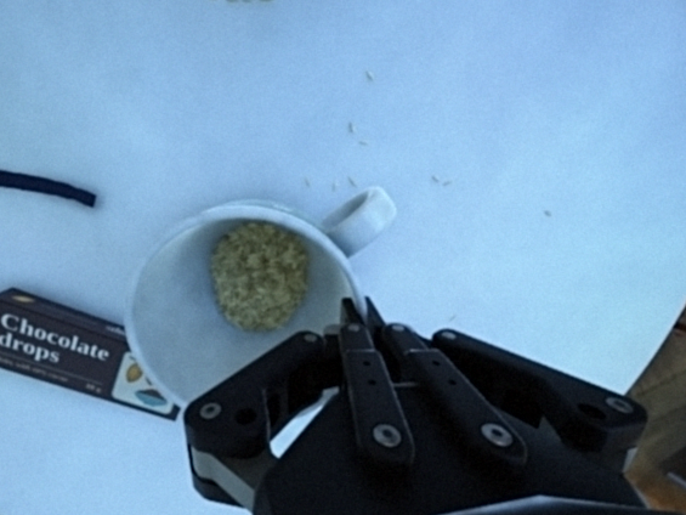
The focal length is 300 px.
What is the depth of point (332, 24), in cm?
18.5
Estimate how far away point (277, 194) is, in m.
0.218
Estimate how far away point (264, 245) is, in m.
0.200
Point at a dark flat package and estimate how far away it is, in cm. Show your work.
Pixel: (49, 355)
Edges: (73, 391), (96, 317)
Span in the image = sqrt((96 - 73)^2 + (391 - 317)^2) = 77 px
Physical span ≈ 6.4 cm
Distance = focal length * physical span / span in the image = 300 * 6.4 / 77 = 24.9 cm
